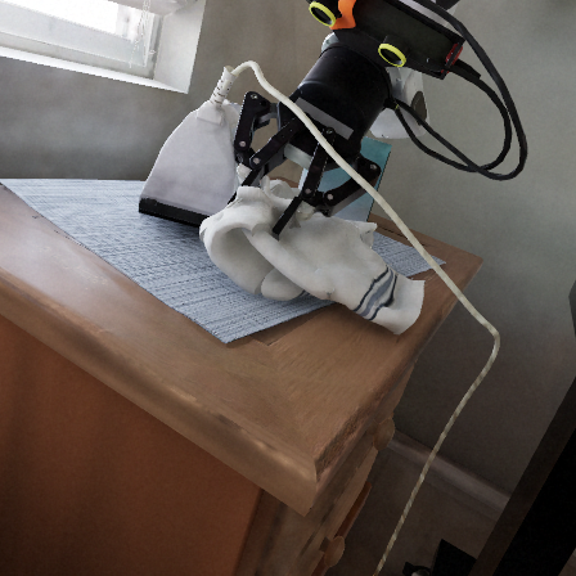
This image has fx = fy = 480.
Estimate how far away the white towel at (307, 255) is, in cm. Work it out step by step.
Real span: about 19.8 cm
Opposite edges: (216, 213), (420, 308)
Span in the image = sqrt((420 - 216)^2 + (308 - 213)^2) = 225 px
Depth = focal length * real span / span in the image = 480 * 19.8 / 225 = 42.2 cm
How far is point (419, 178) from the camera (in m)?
1.102
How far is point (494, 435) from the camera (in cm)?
113.6
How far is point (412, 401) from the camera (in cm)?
121.3
